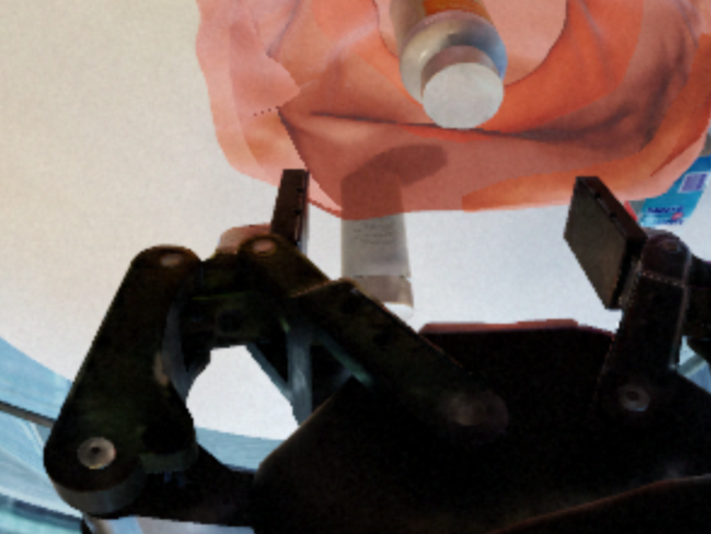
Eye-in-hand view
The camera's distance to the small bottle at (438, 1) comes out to 26.7 centimeters.
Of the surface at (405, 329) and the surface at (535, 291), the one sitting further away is the surface at (535, 291).
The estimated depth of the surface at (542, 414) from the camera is 8.5 centimeters.
